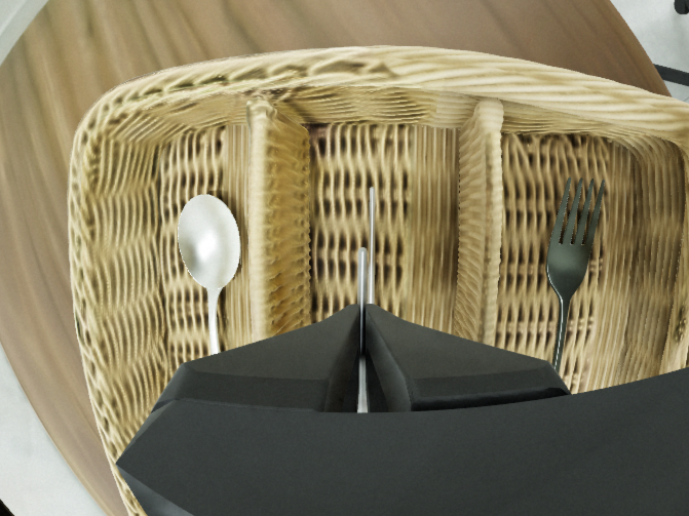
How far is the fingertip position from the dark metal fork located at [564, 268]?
0.119 m
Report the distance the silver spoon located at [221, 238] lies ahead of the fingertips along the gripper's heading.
0.088 m
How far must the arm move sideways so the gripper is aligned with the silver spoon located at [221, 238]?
left by 0.076 m
